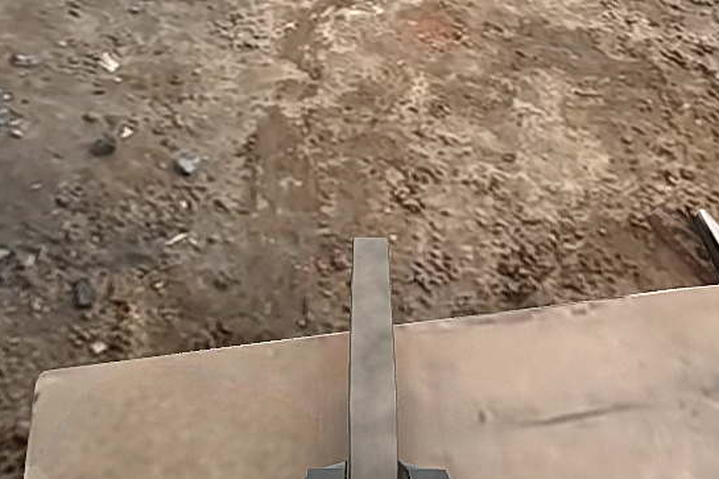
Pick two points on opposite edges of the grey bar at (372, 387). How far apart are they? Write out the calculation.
Real span ≈ 1.7 cm
Opposite edges: (348, 387), (396, 387)
Span in the image = 396 - 348 = 48 px
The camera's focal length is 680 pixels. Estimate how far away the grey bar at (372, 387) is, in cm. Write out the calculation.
Distance from the camera = focal length · real span / span in the image = 680 · 1.7 / 48 = 24.1 cm
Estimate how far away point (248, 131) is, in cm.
55.4
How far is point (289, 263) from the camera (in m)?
0.49
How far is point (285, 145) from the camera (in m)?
0.55
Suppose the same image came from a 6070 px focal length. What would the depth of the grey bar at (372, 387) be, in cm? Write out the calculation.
Distance from the camera = focal length · real span / span in the image = 6070 · 1.7 / 48 = 215.0 cm
